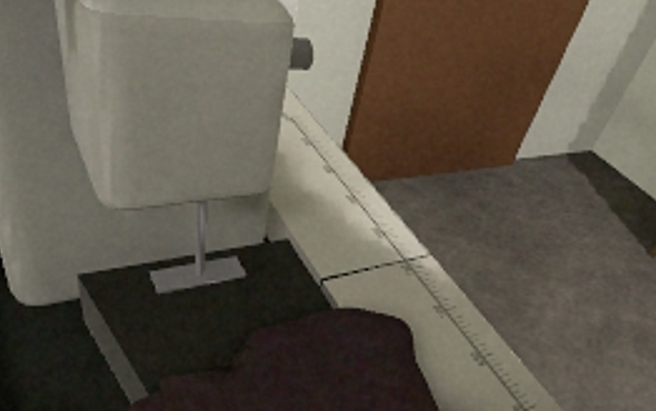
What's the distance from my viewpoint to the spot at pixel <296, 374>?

roughly 346 mm

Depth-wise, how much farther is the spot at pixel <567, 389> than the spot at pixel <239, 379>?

roughly 1017 mm

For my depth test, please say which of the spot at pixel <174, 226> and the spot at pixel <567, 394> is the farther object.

the spot at pixel <567, 394>

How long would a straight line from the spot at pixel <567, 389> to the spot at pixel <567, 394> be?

roughly 18 mm

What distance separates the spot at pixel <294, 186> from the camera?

roughly 522 mm

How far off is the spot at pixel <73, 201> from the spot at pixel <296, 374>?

roughly 183 mm

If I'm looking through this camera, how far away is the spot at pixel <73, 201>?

roughly 382 mm

